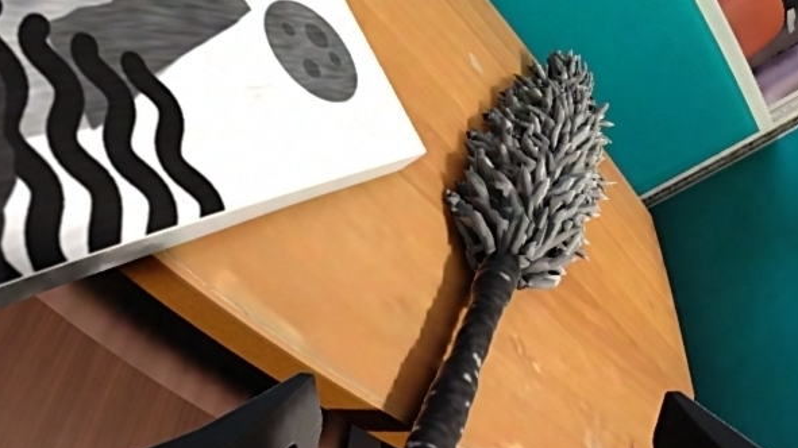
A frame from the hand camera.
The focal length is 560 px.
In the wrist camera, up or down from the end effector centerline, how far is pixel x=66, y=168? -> 3.6 centimetres up.
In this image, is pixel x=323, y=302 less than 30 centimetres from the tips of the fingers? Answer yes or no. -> Yes.
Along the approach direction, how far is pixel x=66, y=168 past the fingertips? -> 4.1 centimetres.
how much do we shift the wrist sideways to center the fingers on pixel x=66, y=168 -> 12.7 centimetres to the left.
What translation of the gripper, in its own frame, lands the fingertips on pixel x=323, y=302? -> 7.7 centimetres to the left, 5.3 centimetres down, 11.8 centimetres forward.
